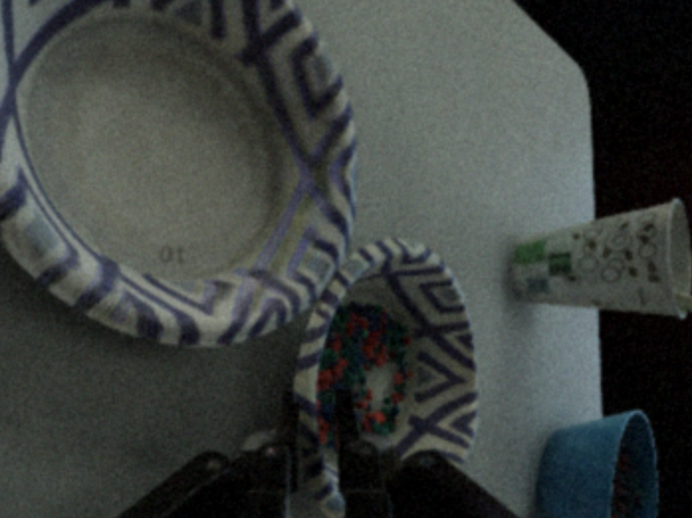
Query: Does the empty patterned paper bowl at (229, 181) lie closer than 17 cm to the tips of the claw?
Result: Yes
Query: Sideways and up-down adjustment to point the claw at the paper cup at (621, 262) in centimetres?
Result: Shift 21.8 cm to the right and 2.9 cm up.
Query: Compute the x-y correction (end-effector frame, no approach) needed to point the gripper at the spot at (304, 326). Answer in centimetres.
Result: 0.6 cm to the left and 2.1 cm up.
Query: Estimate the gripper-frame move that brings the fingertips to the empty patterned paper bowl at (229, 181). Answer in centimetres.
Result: The fingertips will meet the empty patterned paper bowl at (229, 181) after a gripper-frame move of 3.9 cm to the left, 9.4 cm up and 3.6 cm forward.
